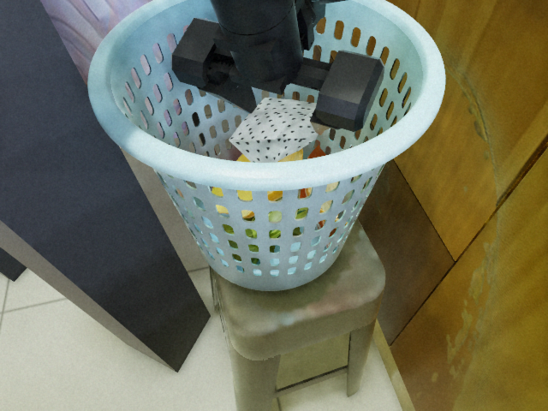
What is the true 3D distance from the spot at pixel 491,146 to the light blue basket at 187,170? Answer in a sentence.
The distance of the spot at pixel 491,146 from the light blue basket at 187,170 is about 27.3 cm.
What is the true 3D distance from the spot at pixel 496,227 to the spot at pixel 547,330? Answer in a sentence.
The distance of the spot at pixel 496,227 from the spot at pixel 547,330 is about 9.5 cm.
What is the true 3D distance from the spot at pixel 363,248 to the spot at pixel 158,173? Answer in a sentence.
The distance of the spot at pixel 363,248 from the spot at pixel 158,173 is about 28.9 cm.
